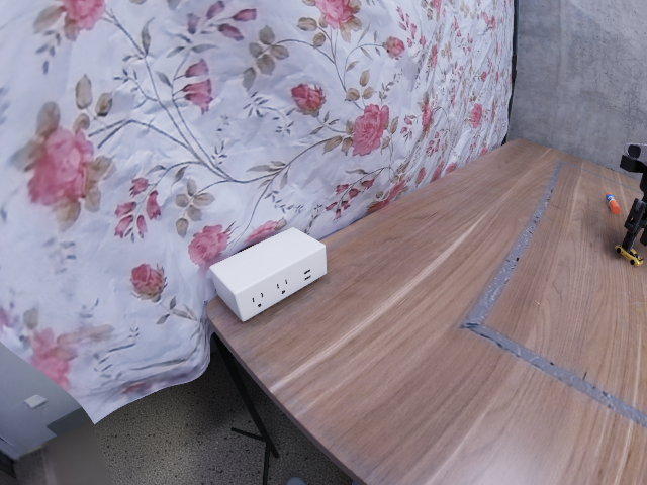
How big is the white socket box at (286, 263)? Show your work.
True size ≈ 14.8 cm
Edge pixels: (220, 297), (324, 245)
Apparent size = √((324 − 220)² + (297 − 245)²) = 116 px
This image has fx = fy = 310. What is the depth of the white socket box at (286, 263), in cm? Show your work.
Depth = focal length × true size / apparent size = 310 × 14.8 / 116 = 39.6 cm
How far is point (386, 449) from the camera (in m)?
0.22
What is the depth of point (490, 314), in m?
0.34
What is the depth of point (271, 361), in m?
0.31
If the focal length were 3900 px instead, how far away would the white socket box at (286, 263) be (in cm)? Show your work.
Depth = focal length × true size / apparent size = 3900 × 14.8 / 116 = 497.6 cm
